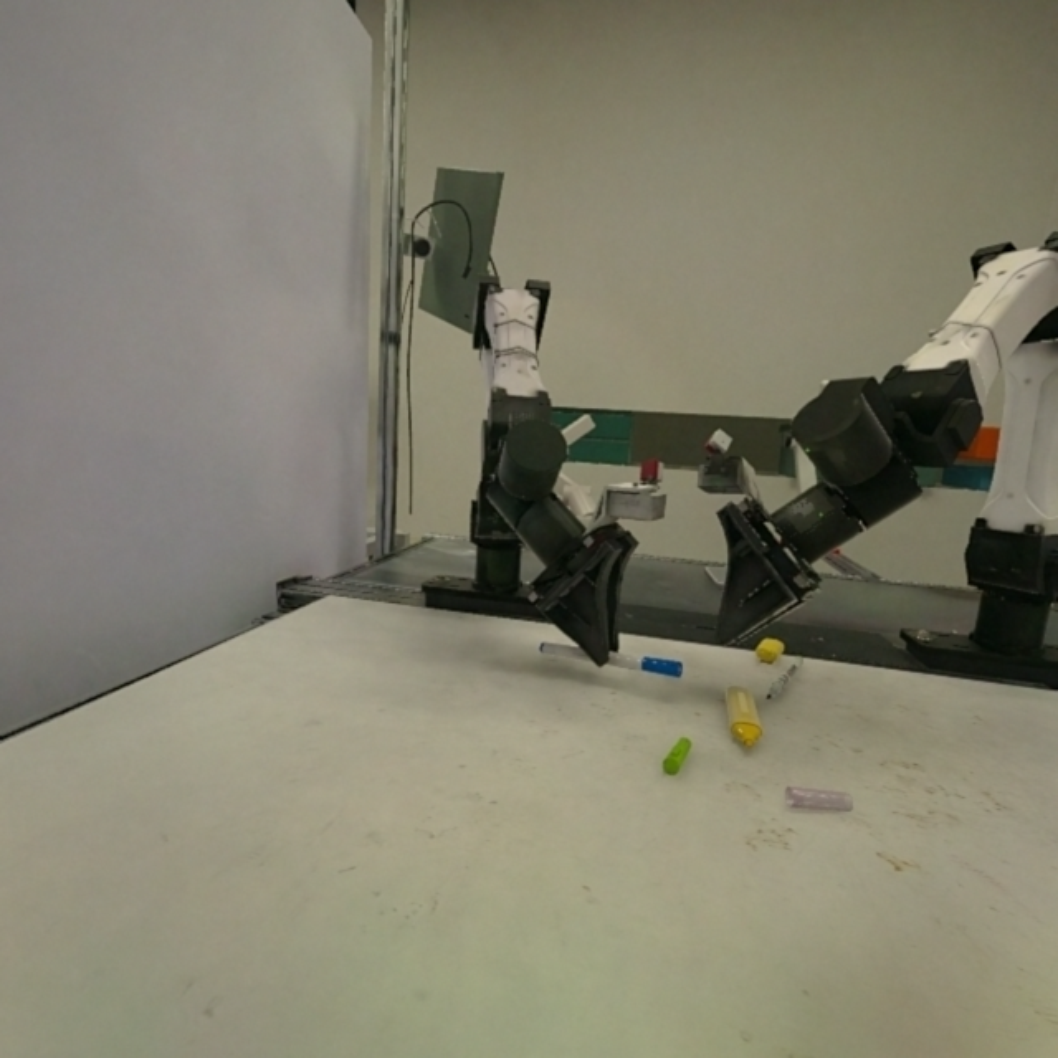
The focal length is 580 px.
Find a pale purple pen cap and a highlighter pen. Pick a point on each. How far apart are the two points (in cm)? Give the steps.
Pale purple pen cap: at (792, 794), depth: about 38.4 cm
Highlighter pen: at (744, 728), depth: about 46.9 cm
Difference across the image: about 1.5 cm
Depth difference = 46.9 - 38.4 = 8.5 cm
Straight-line distance = sqrt(difference across the image^2 + depth difference^2) = sqrt(1.5^2 + 8.5^2) = 8.6 cm
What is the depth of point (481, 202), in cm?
98.0
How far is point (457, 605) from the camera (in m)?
0.785
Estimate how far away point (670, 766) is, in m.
0.418
